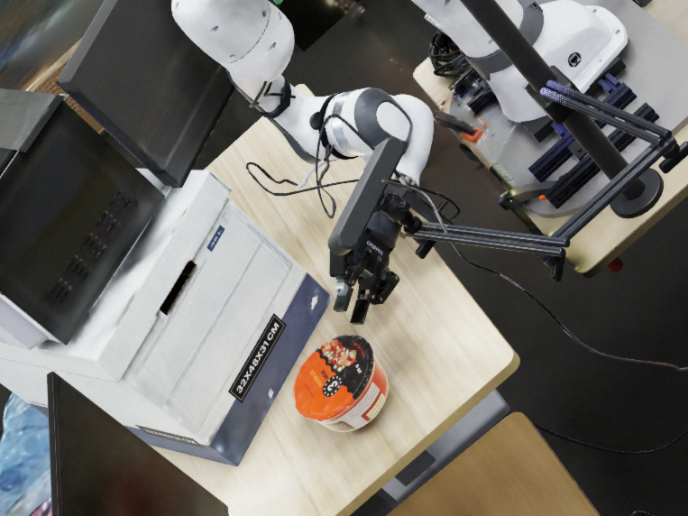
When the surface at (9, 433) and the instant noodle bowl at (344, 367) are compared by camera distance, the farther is the surface at (9, 433).
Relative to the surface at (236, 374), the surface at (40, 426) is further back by 133 centimetres.
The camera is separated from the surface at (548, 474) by 246 centimetres.
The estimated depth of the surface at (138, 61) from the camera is 264 centimetres.
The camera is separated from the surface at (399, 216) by 240 centimetres.
